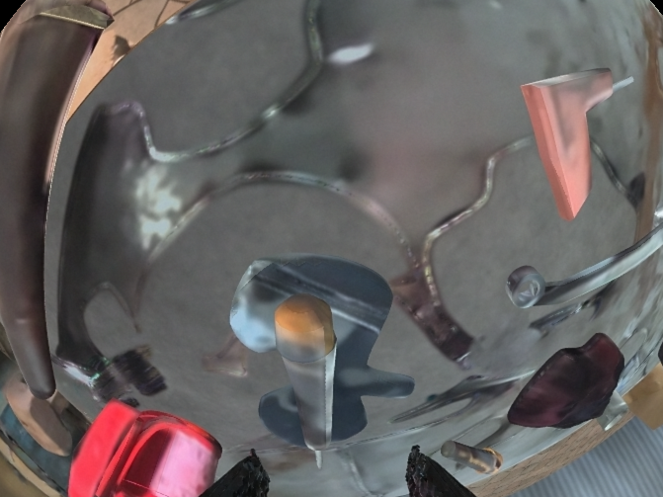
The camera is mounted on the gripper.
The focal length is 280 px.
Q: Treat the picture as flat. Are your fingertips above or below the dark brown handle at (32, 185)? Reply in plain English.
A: The fingertips appear below the dark brown handle at (32, 185) in the picture.
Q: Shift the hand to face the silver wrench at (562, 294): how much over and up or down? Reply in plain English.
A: The sideways and vertical offset from the gripper's axis to the silver wrench at (562, 294) is 5.1 inches right and 1.4 inches up.
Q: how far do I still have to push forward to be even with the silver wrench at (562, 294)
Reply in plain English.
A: In the pointing direction, the distance still to close between the jaws and the silver wrench at (562, 294) is 2.5 inches.
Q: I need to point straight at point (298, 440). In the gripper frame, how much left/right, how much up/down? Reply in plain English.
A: In the gripper's frame, pointing the fingers straight at point (298, 440) calls for a shift of 1.1 inches left and 3.3 inches down.
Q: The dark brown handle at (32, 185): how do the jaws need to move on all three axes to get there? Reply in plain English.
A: Relative to the jaws and in their own frame, the dark brown handle at (32, 185) is 5.5 inches left, 3.9 inches up and 0.7 inches forward.
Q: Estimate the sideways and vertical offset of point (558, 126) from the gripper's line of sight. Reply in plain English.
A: Relative to where the gripper currently aims, point (558, 126) lies 3.8 inches right and 4.7 inches up.
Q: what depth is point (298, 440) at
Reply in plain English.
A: From where the picture was taken, point (298, 440) is about 7.2 inches away.
